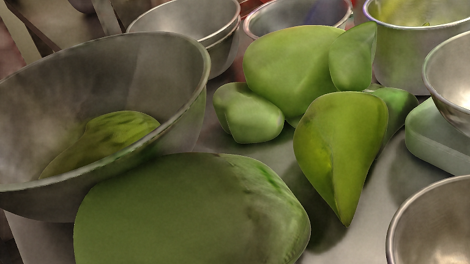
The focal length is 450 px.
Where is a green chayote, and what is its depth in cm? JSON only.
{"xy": [336, 142], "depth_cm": 40.5}
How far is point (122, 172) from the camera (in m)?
0.414
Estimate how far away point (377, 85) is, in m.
0.559
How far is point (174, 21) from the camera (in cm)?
75.5
